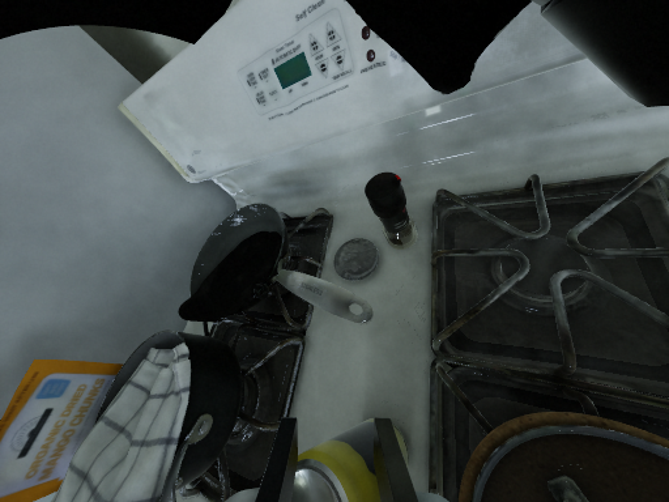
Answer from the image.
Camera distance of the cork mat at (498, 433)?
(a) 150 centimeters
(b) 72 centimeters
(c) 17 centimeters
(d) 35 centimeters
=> (c)
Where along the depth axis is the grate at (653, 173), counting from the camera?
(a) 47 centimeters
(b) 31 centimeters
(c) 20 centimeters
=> (c)
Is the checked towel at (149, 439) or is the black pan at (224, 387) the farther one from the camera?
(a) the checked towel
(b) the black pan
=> (b)
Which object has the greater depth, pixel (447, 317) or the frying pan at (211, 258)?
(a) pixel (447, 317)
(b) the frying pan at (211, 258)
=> (b)
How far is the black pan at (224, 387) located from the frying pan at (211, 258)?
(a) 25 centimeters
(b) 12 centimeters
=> (a)
